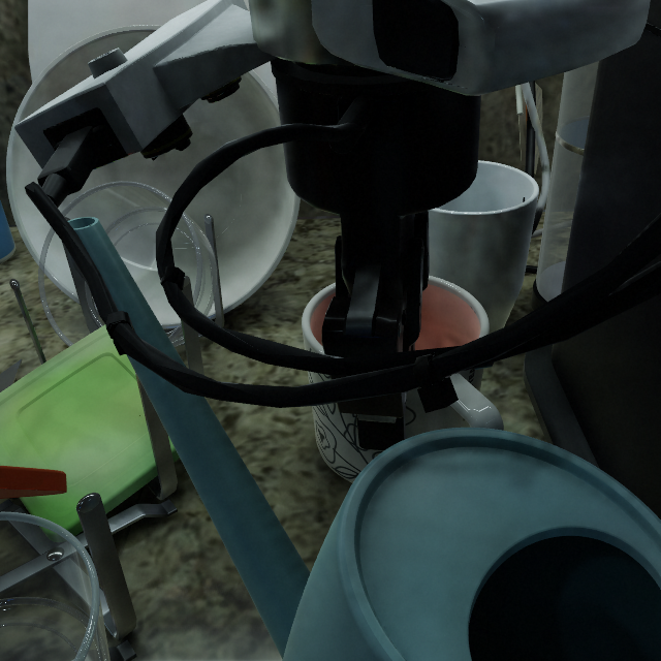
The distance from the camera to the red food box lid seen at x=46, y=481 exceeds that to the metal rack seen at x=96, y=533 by 51 mm.
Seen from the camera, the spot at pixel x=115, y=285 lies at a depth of 277 mm.
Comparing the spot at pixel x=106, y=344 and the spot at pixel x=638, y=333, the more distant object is the spot at pixel x=106, y=344.
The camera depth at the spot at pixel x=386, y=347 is 247 mm.
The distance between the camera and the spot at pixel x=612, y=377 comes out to 364 mm.
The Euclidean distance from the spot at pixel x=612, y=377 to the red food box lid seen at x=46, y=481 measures 283 mm.
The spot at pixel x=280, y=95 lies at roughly 254 mm from the camera.
